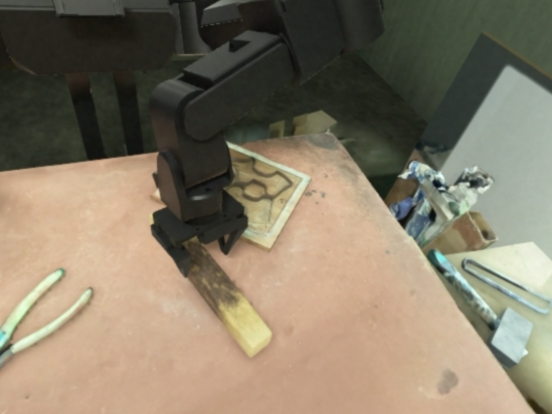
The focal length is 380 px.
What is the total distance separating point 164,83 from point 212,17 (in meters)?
0.308

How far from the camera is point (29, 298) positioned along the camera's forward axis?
54.4 centimetres

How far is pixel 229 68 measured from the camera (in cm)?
39.6

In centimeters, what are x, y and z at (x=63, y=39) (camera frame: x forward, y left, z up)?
(64.0, 35.0, 27.7)

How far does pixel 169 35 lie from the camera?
697mm

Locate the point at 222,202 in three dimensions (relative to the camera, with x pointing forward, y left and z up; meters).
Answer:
(0.515, 0.071, 0.006)

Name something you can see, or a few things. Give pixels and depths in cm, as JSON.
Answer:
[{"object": "crumpled wrapping", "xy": [486, 180], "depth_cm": 92.2}, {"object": "metal handle", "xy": [519, 285], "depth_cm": 77.2}]

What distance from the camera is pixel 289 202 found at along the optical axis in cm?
74.3

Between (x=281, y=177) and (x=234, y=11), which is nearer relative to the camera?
(x=234, y=11)

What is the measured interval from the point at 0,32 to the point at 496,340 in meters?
0.969

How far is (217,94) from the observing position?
0.391 metres

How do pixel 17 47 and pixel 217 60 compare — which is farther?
pixel 17 47

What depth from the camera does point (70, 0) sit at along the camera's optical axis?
55.1 cm

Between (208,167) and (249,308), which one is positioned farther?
(249,308)

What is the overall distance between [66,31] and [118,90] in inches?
9.65

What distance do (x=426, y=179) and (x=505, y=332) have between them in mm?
431

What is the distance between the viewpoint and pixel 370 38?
482 mm

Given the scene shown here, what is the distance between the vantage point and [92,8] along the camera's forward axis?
56.4 centimetres
